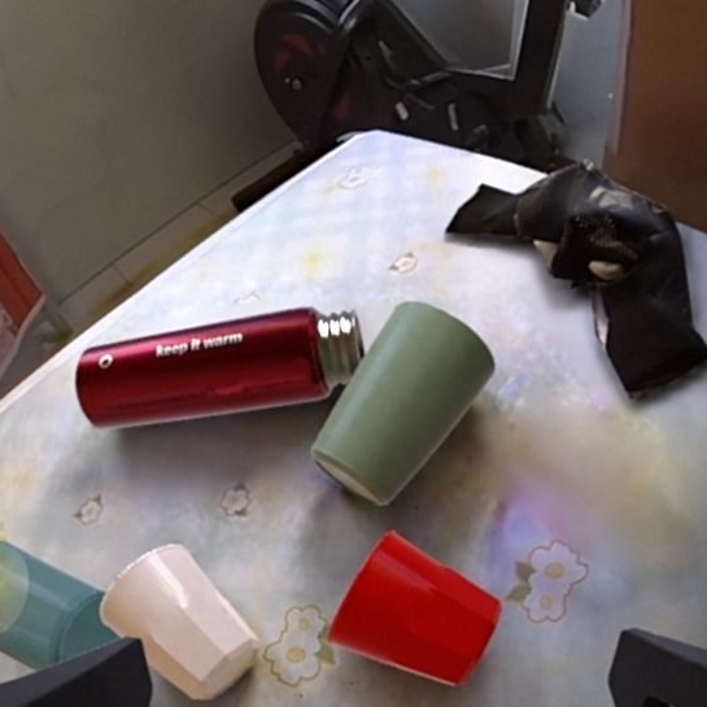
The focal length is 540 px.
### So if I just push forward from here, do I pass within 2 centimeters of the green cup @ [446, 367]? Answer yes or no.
no

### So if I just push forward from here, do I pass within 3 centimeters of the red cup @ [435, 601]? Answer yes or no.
no

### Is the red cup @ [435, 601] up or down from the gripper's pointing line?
Move the gripper down.

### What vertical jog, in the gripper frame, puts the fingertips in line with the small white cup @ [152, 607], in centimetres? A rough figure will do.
Go 9 centimeters down.

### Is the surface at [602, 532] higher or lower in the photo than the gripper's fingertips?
In the photo, the surface at [602, 532] appears higher than the gripper's fingertips.

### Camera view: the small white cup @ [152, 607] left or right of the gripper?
Left, that's it.

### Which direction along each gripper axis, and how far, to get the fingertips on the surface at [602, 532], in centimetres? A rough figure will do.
The gripper should go 13 centimeters right, 7 centimeters down and 18 centimeters forward.

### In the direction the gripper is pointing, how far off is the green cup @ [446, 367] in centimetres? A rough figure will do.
About 21 centimeters along the axis.

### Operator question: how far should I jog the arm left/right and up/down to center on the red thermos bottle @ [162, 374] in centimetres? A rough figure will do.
Shift 13 centimeters left and 1 centimeter up.

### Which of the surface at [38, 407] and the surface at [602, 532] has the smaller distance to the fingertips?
Closest is the surface at [602, 532].

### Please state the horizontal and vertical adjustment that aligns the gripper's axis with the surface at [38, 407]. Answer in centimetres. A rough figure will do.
The sideways and vertical offset from the gripper's axis to the surface at [38, 407] is 28 centimeters left and 4 centimeters down.

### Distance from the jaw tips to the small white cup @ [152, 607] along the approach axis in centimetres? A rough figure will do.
Still 14 centimeters.

